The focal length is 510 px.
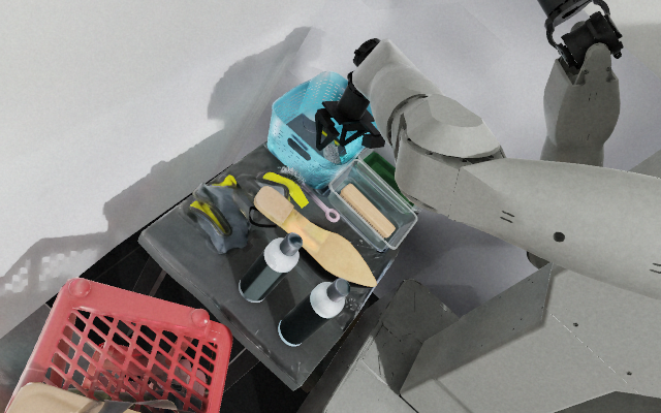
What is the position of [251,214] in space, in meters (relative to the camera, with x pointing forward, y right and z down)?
(0.921, -0.144, 0.014)

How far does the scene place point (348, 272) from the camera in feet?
2.985

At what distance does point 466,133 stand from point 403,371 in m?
0.732

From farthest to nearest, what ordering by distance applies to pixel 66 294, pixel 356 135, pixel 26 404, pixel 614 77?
pixel 356 135 > pixel 614 77 > pixel 66 294 > pixel 26 404

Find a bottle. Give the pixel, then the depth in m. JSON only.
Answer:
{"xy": [291, 327], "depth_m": 0.783}

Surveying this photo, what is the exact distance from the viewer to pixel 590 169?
49.2 centimetres

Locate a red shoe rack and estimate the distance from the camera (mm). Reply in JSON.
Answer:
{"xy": [55, 345], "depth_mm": 635}

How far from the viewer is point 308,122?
113.7cm

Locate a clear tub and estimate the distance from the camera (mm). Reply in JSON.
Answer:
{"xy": [391, 212], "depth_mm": 1102}

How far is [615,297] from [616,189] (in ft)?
0.970

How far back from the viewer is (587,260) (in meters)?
0.480

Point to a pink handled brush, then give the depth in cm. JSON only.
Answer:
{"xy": [305, 188], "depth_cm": 102.6}

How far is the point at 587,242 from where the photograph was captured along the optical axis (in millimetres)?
470

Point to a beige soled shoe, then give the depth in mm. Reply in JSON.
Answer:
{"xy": [348, 261], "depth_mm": 922}

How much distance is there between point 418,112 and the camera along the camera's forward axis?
24.02 inches

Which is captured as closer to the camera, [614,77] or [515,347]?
[614,77]

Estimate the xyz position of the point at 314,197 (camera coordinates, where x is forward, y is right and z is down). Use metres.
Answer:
(1.024, -0.032, -0.018)

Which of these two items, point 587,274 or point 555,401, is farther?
point 555,401

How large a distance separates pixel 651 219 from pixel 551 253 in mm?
91

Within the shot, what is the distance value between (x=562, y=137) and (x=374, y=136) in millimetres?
340

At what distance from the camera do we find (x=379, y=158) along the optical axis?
3.917 feet

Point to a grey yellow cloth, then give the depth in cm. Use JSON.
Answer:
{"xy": [229, 209], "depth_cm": 88.5}

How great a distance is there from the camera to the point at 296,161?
1.018 meters
